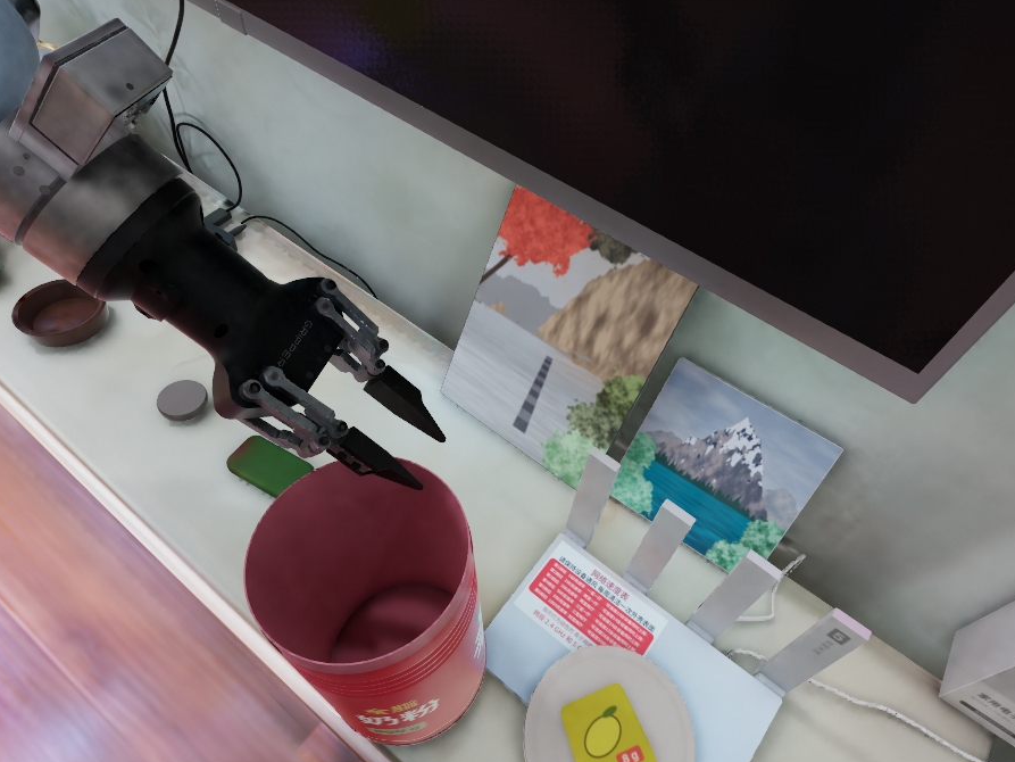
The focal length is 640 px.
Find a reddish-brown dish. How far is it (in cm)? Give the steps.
Location: (71, 322)
Edge pixels: (23, 295), (94, 335)
Size in pixels = sqrt((94 - 23)^2 + (335 - 295)^2) = 81 px
Physical size ≈ 8.8 cm
Distance from the camera = focal length * physical size / size in pixels = 640 * 8.8 / 81 = 69.5 cm
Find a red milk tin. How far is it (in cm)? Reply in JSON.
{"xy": [331, 558], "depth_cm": 47.5}
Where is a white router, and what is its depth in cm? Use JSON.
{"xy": [576, 612], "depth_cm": 55.3}
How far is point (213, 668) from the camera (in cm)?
91.9
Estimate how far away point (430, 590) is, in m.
0.563
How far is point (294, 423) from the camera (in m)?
0.323
